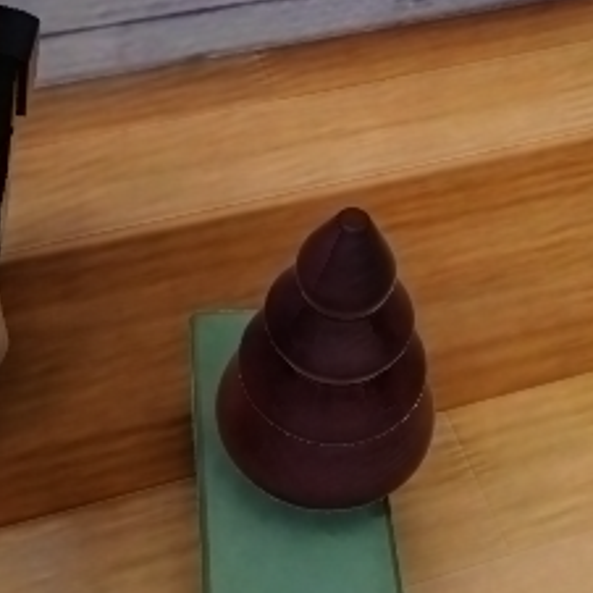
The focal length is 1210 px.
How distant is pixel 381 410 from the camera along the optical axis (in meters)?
0.17

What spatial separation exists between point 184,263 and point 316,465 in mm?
88

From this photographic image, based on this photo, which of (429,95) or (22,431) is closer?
(22,431)

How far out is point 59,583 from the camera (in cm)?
20.8

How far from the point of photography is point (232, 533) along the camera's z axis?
182 millimetres

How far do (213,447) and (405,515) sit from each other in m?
0.05

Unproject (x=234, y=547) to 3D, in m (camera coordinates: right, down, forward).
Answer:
(-0.009, 0.037, 0.181)

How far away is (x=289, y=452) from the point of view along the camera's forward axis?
0.17 metres

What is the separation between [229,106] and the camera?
280 millimetres

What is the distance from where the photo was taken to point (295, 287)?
0.16m

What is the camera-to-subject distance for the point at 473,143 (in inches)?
10.92

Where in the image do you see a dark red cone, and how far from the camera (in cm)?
(345, 337), 15.9 cm

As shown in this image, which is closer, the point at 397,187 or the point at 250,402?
the point at 250,402

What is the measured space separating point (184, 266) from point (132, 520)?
0.192 feet

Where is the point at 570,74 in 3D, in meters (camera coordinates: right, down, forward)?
(0.067, -0.054, 0.293)

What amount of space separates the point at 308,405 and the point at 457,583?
0.207 ft

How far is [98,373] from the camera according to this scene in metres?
0.23
